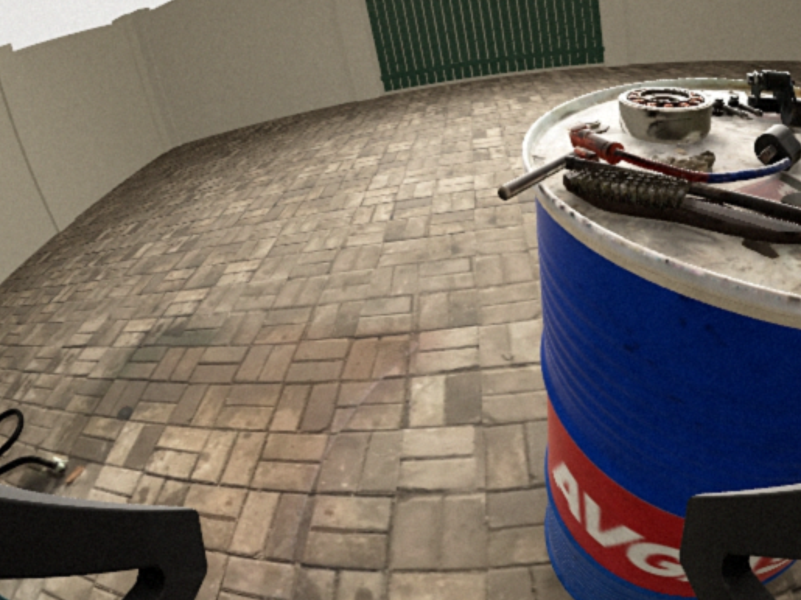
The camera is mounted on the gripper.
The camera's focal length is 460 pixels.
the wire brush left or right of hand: right
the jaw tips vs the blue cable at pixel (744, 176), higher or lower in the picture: lower
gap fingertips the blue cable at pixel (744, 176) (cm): 38.4
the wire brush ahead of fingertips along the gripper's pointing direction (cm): 24.9
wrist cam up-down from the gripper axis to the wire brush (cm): up: 12.0
